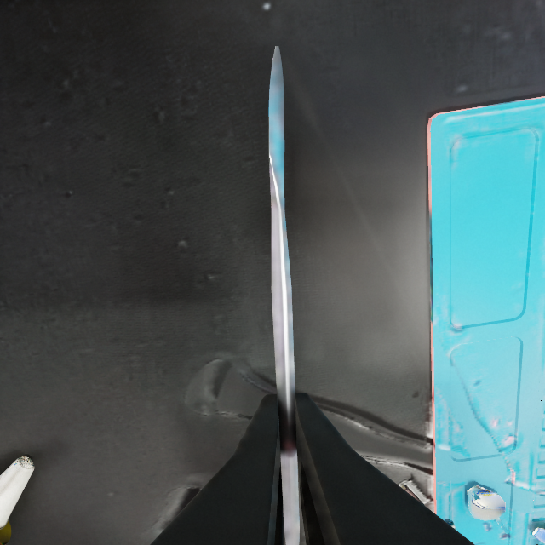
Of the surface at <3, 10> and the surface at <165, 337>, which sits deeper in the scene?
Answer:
surface at <165, 337>
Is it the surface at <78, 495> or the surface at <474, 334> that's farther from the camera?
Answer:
surface at <78, 495>
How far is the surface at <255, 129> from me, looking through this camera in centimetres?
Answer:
12.7
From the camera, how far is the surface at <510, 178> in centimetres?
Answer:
13.3
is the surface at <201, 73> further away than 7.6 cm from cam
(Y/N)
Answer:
Y
